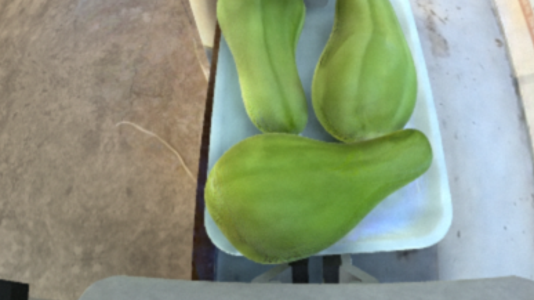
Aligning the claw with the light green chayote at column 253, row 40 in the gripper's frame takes 36 mm left and 120 mm up.
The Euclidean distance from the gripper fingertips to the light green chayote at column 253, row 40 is 131 mm.
